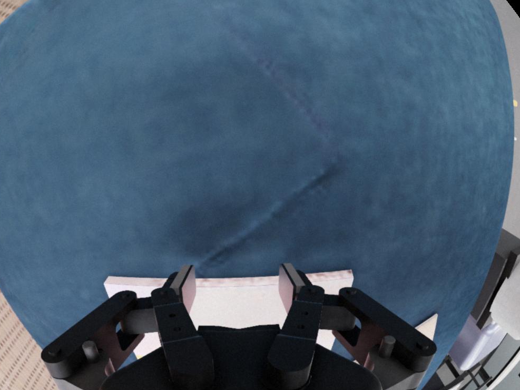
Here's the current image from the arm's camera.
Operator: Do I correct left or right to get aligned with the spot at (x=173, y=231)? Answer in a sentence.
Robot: The spot at (x=173, y=231) lies to the gripper's left.
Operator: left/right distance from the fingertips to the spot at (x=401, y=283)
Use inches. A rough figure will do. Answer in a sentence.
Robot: Measured sideways from the fingers, the position of the spot at (x=401, y=283) is 7 inches to the right.
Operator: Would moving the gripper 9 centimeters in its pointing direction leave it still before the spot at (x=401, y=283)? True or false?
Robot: false
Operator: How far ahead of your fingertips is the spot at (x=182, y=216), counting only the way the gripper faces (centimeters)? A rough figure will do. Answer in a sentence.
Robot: Along the tool axis, the spot at (x=182, y=216) sits beyond the tool tip by 2 centimeters.
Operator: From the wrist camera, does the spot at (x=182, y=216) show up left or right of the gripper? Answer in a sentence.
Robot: The spot at (x=182, y=216) is positioned to the gripper's left.
